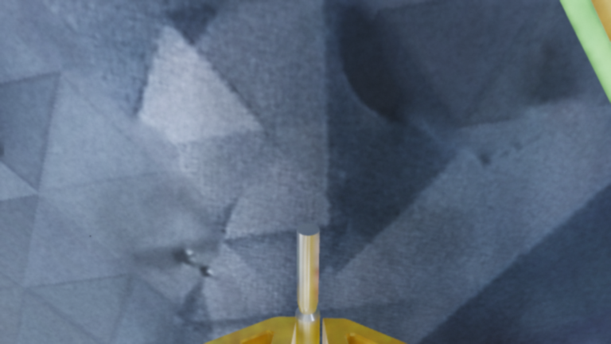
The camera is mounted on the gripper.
[request] What's the camera depth reading for the spot at pixel x=121, y=281? Reply in plain English.
[reply] The estimated depth of the spot at pixel x=121, y=281 from the camera is 116 mm.
[request] How far from the spot at pixel x=388, y=80 is the silver rod at x=309, y=313? Reply in plain English.
[reply] From the silver rod at x=309, y=313 to the spot at pixel x=388, y=80 it is 48 mm.
[request] What's the length of the vector from the spot at pixel x=90, y=323 to the spot at pixel x=169, y=200? Reply in plain English.
[reply] The vector from the spot at pixel x=90, y=323 to the spot at pixel x=169, y=200 has a length of 50 mm.
[request] Seen from the camera, which is farther off, the spot at pixel x=90, y=323 or the silver rod at x=309, y=313? Reply in plain English.
[reply] Of the spot at pixel x=90, y=323 and the silver rod at x=309, y=313, the one with the larger depth is the spot at pixel x=90, y=323.
[request] what depth is the spot at pixel x=566, y=4 at
Reply in plain English.
[reply] The camera is separated from the spot at pixel x=566, y=4 by 79 mm.
